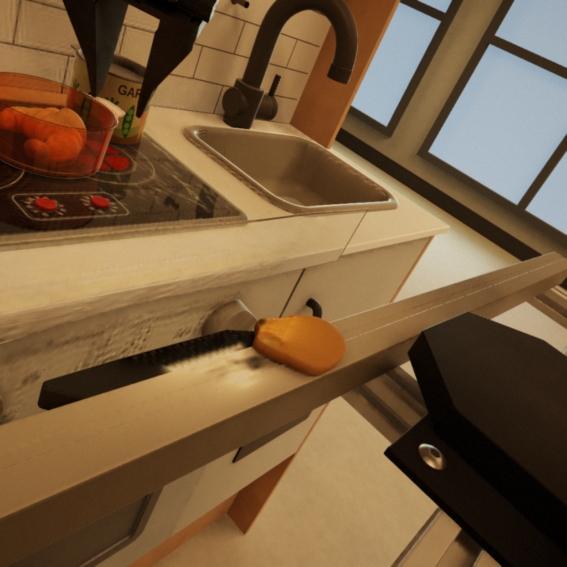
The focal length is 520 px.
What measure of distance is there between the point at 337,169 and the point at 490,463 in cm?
57.9

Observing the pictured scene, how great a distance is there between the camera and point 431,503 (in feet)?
4.025

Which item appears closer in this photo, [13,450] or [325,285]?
[13,450]

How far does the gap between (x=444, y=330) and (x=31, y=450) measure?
0.473 ft

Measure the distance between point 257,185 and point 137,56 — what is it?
0.610 feet

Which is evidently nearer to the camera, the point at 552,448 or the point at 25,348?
the point at 552,448

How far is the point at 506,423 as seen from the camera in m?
0.158

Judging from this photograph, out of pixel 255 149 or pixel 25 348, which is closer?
pixel 25 348

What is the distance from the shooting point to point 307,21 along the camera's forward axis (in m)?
0.661

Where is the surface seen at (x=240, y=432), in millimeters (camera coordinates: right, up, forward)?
(-12, -42, 146)

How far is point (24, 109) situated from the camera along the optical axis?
1.199 ft

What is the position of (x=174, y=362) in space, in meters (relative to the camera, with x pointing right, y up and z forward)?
(-0.030, -0.022, 0.146)

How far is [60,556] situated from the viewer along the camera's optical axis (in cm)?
45.2

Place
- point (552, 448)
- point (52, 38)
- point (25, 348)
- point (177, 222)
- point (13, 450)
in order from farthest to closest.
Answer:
1. point (52, 38)
2. point (177, 222)
3. point (25, 348)
4. point (552, 448)
5. point (13, 450)

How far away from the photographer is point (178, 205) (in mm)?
386

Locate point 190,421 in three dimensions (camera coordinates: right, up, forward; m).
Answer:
(-0.023, -0.034, 0.128)

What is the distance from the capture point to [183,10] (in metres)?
0.287

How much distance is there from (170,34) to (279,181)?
426 millimetres

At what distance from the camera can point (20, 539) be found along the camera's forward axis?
0.101m

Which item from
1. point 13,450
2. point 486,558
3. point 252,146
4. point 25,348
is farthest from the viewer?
point 252,146

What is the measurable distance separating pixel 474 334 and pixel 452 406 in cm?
5.7

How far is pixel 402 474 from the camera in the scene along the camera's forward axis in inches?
49.99

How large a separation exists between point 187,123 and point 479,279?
386 millimetres
